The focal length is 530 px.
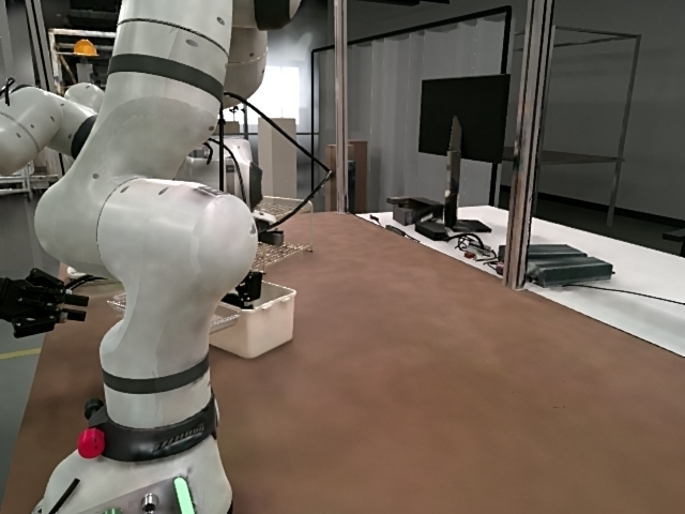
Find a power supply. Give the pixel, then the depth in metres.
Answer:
(560, 270), 1.481 metres

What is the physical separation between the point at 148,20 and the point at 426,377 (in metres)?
0.735

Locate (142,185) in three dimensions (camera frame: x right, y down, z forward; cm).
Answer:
(-18.9, -6.7, 50.5)

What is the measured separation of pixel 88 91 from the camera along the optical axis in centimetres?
118.1

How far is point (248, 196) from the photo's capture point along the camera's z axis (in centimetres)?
93.2

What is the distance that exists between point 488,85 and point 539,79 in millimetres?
635

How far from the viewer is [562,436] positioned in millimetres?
811

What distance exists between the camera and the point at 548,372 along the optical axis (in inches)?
39.66

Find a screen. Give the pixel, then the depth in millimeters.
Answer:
(469, 131), 2054 millimeters

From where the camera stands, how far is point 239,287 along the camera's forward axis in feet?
3.525

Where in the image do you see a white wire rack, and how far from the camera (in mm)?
(306, 248), 1783 mm

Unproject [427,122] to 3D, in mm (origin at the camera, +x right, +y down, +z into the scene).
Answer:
(366, -577, 2295)

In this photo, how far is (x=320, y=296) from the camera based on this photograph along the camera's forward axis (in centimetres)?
139.2

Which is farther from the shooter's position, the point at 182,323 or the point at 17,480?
the point at 17,480

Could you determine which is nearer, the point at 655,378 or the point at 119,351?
the point at 119,351

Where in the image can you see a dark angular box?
(431, 210)

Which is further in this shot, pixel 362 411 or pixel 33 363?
pixel 33 363

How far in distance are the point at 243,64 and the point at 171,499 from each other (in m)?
0.559

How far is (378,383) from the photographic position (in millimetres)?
956

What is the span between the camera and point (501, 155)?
6.350ft

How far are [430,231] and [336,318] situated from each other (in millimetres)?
868
